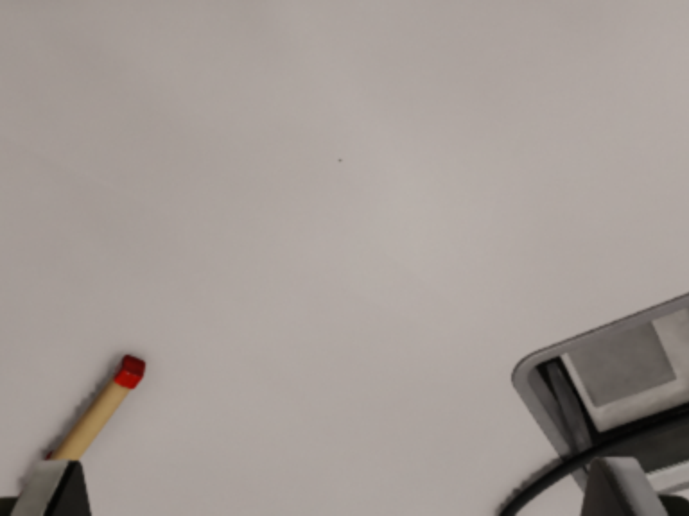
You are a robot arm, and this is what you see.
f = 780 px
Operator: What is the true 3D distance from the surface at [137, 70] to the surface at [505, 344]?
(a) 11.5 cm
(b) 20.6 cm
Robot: (b) 20.6 cm
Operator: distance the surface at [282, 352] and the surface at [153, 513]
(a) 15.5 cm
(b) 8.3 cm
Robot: (a) 15.5 cm
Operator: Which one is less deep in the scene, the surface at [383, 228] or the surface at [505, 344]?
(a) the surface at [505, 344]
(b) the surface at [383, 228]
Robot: (b) the surface at [383, 228]
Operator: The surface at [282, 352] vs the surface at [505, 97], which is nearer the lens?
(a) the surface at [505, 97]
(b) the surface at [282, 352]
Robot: (a) the surface at [505, 97]
